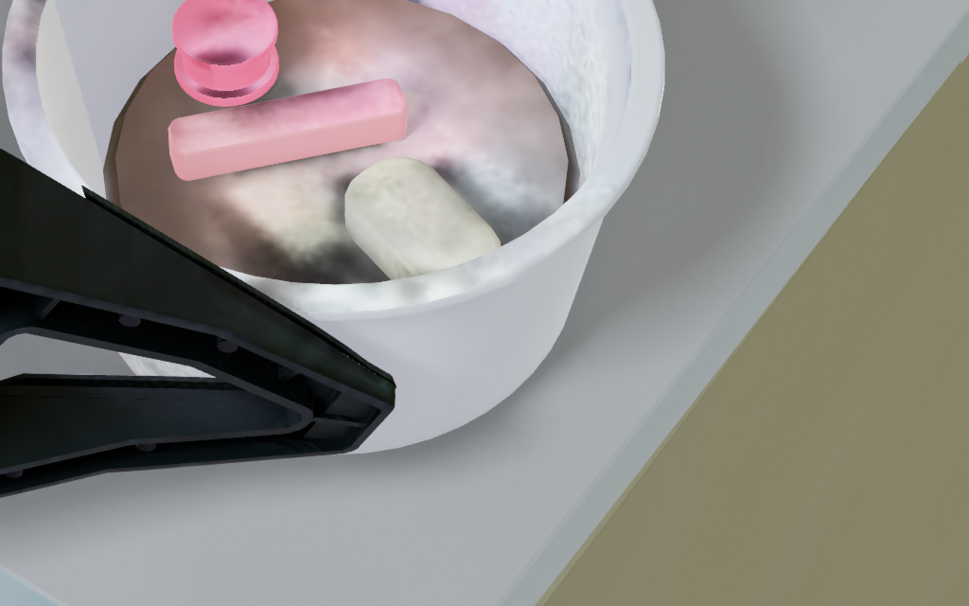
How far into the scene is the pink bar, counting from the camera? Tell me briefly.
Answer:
Depth: 47.8 centimetres.
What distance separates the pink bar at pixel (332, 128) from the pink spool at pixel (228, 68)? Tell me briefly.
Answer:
I'd say 1.8 centimetres.
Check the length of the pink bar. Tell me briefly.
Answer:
Around 3.6 centimetres long.
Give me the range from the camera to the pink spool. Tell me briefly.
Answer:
Roughly 48.0 centimetres.
